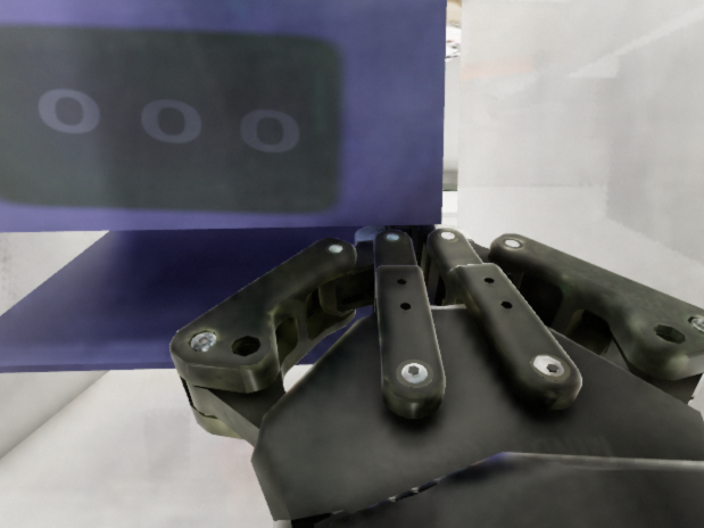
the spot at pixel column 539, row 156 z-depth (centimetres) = 21.7
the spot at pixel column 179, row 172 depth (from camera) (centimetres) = 11.8
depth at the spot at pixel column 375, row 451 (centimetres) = 6.4
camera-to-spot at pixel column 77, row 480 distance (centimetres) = 17.0
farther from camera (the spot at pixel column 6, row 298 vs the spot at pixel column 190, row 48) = spot at pixel column 6, row 298
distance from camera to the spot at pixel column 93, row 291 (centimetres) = 17.6
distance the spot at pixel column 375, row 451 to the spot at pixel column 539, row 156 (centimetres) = 20.5
